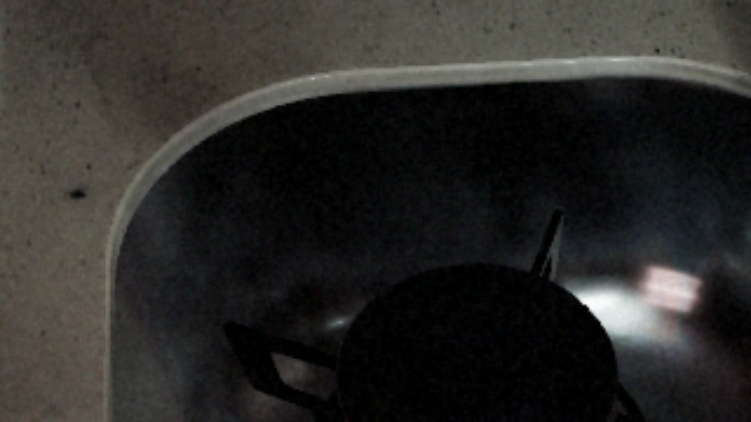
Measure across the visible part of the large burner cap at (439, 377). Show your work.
Real size ≈ 10.1 cm
Opposite edges: (335, 377), (619, 377)
Size in pixels = 619 − 335 = 284 px
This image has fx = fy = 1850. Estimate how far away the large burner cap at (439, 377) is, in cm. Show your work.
Depth = focal length × real size ÷ size in pixels = 1850 × 10.1 ÷ 284 = 65.8 cm
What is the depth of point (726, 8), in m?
0.75
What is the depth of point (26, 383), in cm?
61.5
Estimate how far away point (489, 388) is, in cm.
65.5
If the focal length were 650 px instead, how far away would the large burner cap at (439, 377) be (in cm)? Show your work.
Depth = focal length × real size ÷ size in pixels = 650 × 10.1 ÷ 284 = 23.1 cm
